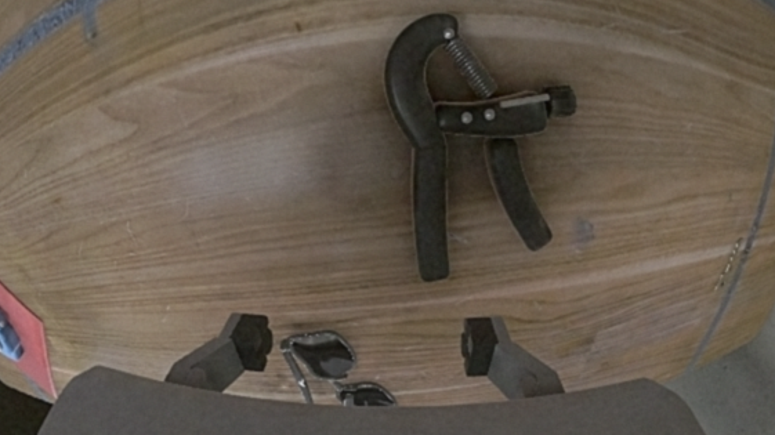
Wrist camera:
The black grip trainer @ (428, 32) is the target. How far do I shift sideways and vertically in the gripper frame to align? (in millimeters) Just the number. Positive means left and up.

[-28, 114]

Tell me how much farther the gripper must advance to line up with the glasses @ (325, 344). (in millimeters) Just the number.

83

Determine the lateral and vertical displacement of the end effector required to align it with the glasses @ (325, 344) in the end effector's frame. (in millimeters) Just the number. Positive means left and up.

[41, -95]

